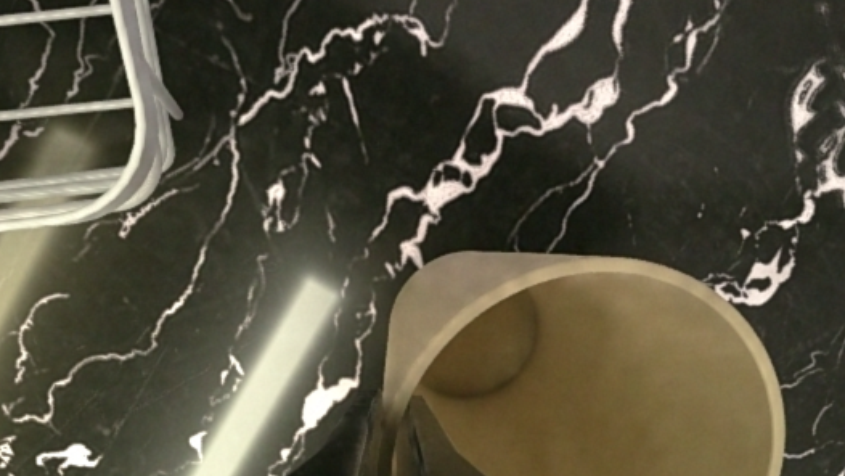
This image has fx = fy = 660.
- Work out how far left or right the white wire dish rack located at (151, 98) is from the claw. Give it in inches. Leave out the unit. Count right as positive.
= -2.0
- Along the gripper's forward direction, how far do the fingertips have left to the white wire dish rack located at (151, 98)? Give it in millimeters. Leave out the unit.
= 49
